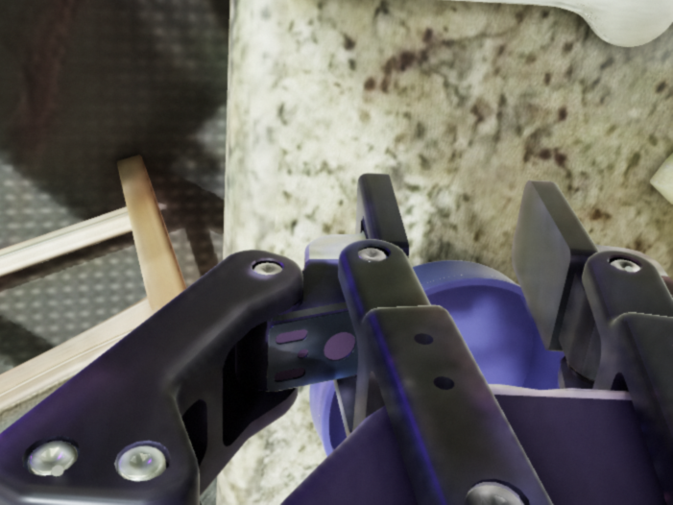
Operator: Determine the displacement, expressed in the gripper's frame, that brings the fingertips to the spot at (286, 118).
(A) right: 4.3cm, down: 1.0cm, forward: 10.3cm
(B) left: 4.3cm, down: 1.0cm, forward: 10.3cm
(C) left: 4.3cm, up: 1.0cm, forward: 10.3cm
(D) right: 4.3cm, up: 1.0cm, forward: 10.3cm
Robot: (B) left: 4.3cm, down: 1.0cm, forward: 10.3cm
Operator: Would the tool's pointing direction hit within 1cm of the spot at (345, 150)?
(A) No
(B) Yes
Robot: (A) No
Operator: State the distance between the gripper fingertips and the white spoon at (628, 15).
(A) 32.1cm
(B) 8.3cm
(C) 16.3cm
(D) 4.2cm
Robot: (C) 16.3cm
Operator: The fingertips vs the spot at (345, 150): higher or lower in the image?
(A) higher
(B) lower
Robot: (B) lower
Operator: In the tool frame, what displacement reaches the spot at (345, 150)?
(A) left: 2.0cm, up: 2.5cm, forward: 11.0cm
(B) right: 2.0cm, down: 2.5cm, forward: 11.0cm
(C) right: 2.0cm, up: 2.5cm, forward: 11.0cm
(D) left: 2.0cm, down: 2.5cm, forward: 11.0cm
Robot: (D) left: 2.0cm, down: 2.5cm, forward: 11.0cm
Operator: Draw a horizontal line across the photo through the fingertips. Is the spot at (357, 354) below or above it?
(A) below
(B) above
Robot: (A) below
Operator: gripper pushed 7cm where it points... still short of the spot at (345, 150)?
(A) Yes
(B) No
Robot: (A) Yes
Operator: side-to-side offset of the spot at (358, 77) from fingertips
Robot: left: 1.6cm
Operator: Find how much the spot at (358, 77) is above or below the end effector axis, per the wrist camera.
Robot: up: 0.3cm
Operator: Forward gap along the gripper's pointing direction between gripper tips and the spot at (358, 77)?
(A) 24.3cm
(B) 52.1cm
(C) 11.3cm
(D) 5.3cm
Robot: (C) 11.3cm
